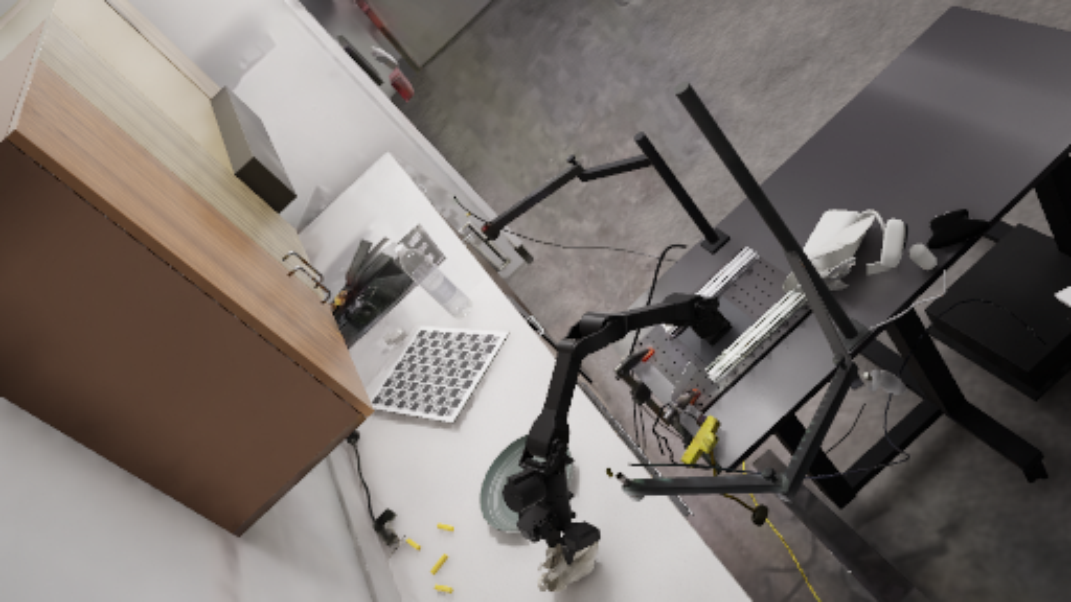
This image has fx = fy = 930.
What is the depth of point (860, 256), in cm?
198.4
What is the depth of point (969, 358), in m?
2.52
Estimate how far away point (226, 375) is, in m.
1.59
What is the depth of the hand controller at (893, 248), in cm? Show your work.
Physical size ≈ 9.5 cm
Edge pixels: (891, 267), (898, 219)
Apparent size = √((898 − 891)² + (267 − 219)²) = 49 px
Distance = focal length × physical size / apparent size = 930 × 9.5 / 49 = 180.3 cm
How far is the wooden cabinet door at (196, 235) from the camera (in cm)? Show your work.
Physical size ≈ 76.3 cm
Edge pixels: (19, 96), (353, 359)
Apparent size = √((353 − 19)² + (359 − 96)²) = 425 px
Distance = focal length × physical size / apparent size = 930 × 76.3 / 425 = 167.0 cm
